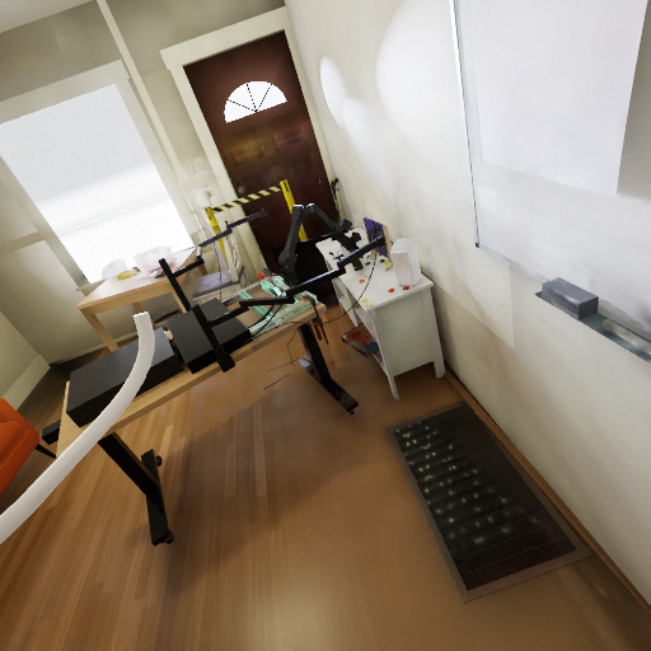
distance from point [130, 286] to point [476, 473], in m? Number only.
2.70

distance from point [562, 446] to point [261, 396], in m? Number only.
1.75

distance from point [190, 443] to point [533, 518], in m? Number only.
1.87

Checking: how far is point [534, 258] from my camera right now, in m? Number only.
1.01

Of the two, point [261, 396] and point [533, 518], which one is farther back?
point [261, 396]

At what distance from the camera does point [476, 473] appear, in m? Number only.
1.61

